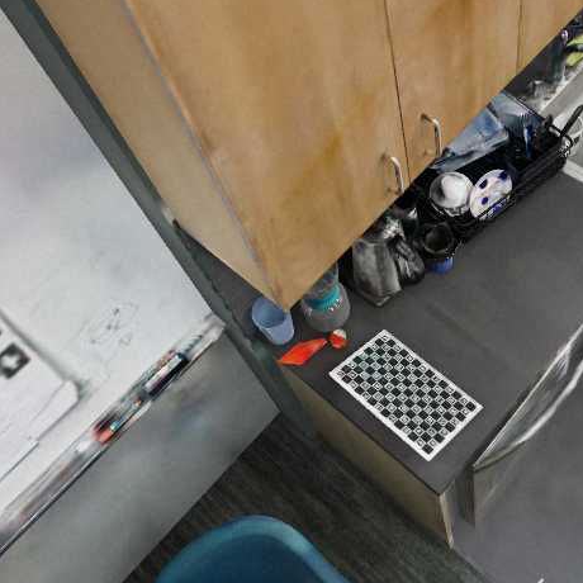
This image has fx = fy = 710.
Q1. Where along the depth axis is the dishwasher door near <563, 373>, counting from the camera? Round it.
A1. ~182 centimetres.

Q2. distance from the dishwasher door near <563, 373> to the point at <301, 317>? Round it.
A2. ~69 centimetres.

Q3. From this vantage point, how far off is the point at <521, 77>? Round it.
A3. ~205 centimetres.

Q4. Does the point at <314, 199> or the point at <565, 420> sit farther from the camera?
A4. The point at <565, 420>.

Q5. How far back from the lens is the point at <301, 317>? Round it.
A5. ~183 centimetres.

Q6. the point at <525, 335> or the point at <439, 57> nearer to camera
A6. The point at <439, 57>.

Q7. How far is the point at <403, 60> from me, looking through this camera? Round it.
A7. ~108 centimetres.

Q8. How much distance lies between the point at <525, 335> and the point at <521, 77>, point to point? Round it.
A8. ~84 centimetres.

